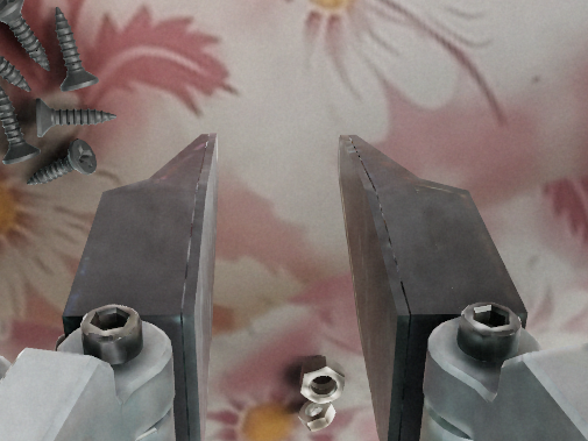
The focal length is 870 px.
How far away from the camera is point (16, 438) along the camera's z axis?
55 millimetres

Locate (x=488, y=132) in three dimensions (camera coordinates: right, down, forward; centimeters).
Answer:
(4.2, -1.9, 18.9)

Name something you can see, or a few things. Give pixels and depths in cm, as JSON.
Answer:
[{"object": "dark screw", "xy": [8, 71], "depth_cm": 17.4}, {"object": "hex nut", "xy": [323, 367], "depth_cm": 21.1}]

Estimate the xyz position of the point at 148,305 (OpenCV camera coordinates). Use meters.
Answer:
(-0.014, 0.008, 0.083)

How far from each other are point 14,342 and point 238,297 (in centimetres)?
5.6

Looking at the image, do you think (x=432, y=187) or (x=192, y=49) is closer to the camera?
(x=432, y=187)

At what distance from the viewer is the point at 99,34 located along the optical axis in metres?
0.175

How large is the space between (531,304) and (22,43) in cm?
13.0

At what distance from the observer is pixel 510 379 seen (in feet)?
0.218

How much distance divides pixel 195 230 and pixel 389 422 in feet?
0.096

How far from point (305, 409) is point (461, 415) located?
5.86 inches

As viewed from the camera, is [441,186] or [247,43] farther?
[247,43]

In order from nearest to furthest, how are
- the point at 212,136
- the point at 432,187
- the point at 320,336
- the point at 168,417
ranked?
the point at 168,417 → the point at 432,187 → the point at 212,136 → the point at 320,336

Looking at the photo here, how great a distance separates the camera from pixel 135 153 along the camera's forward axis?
188 millimetres

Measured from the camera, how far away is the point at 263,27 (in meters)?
0.176

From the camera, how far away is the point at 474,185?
0.641 ft

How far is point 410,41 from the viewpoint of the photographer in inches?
7.04

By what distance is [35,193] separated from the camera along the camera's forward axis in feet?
0.628
